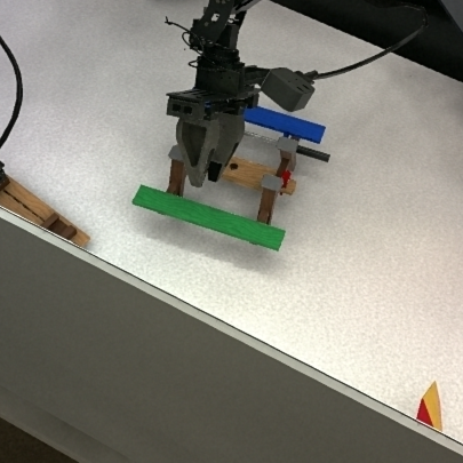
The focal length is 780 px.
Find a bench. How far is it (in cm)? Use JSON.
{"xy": [209, 215], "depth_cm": 95.1}
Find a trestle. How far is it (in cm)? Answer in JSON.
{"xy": [272, 183], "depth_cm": 94.8}
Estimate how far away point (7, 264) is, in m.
0.534
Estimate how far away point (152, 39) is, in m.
1.188
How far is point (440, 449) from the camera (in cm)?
42.0
